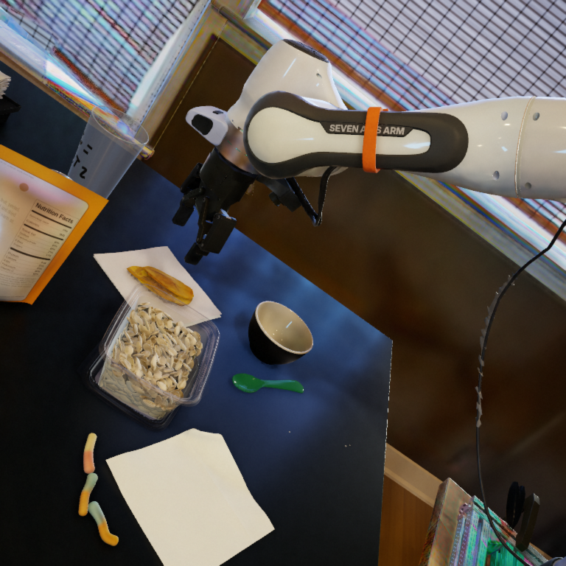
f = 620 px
Q: Compute the depth of the small bowl @ 278,329 in camera coordinates.
a) 203.1 cm
b) 107.0 cm
A: b)
Q: Answer this for the image: the translucent tumbler @ 104,133 closer to the camera than the white napkin @ 187,496?
a) Yes
b) No
A: b)
Q: From this vantage point, how far off is pixel 170,284?
a) 212.6 cm
b) 46.6 cm
c) 99.6 cm
d) 21.8 cm
A: c)
Q: Depth of pixel 132,219 from the viewer?
a) 110.2 cm
b) 58.8 cm
A: a)
Q: Where along the depth axis is pixel 416,541, counting from the camera?
a) 1173.2 cm
b) 209.4 cm
c) 371.9 cm
d) 660.5 cm
A: b)
